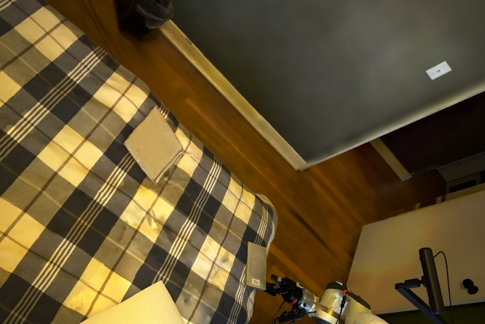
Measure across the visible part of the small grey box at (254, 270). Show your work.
Actual size ≈ 17.2 cm
Edge pixels: (254, 288), (256, 244)
Size in the image = √((256 - 254)² + (288 - 244)²) = 44 px
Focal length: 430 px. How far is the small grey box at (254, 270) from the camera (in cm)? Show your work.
Distance = focal length · actual size / size in the image = 430 · 17.2 / 44 = 168.1 cm
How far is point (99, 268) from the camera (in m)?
1.288
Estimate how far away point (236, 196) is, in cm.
175.6
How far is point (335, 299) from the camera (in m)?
1.661
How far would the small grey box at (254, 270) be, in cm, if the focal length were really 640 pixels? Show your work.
Distance = focal length · actual size / size in the image = 640 · 17.2 / 44 = 250.2 cm
